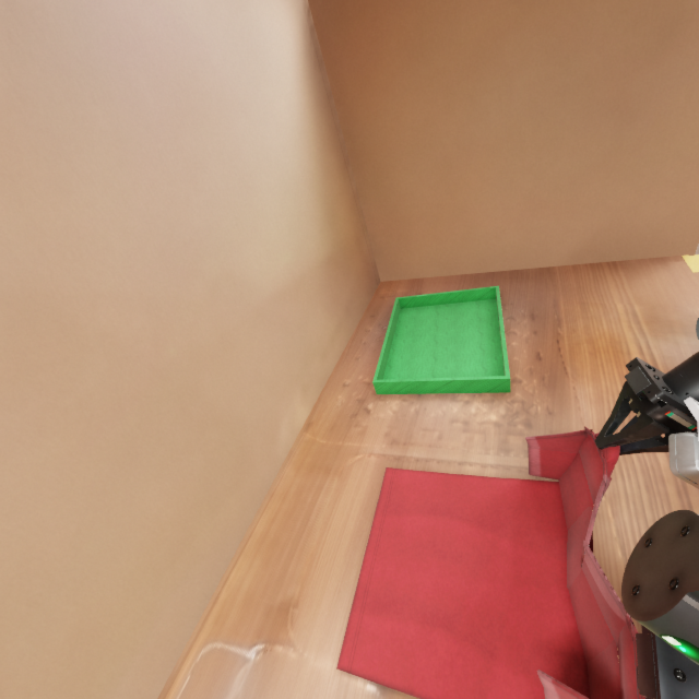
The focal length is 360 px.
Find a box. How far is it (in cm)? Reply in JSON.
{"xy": [463, 321], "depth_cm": 91.7}
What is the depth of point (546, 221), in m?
0.936
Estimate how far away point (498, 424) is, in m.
0.657
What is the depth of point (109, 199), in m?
0.419
